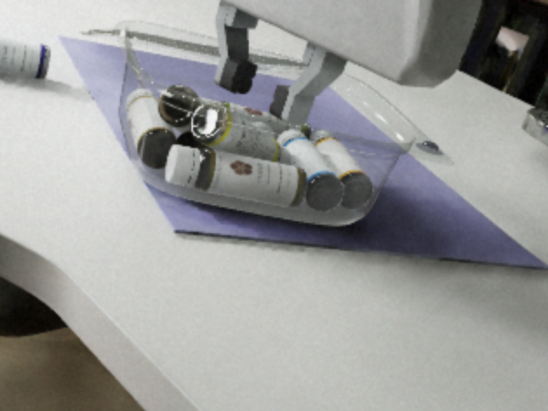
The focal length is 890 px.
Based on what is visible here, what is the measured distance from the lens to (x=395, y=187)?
0.630 metres

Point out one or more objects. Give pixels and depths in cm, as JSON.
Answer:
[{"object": "purple mat", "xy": [446, 229], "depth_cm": 58.3}]

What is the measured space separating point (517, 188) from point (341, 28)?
1.078 feet

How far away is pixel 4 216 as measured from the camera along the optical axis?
41.2 centimetres

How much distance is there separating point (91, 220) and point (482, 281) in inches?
9.12

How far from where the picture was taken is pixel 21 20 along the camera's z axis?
730 millimetres

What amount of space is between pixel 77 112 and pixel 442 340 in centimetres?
27.7

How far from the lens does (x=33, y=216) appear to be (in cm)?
42.1

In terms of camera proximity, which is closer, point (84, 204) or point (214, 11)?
point (84, 204)

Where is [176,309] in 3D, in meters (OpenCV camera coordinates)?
(-0.042, 0.045, 0.385)

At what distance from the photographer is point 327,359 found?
0.387 metres

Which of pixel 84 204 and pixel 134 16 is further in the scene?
pixel 134 16

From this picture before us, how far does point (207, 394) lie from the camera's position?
13.17 inches

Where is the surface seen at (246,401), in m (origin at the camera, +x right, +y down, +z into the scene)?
(-0.011, 0.075, 0.338)

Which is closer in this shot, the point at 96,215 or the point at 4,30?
the point at 96,215

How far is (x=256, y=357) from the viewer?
1.213 ft

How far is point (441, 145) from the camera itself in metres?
0.778

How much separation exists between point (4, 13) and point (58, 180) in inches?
12.66
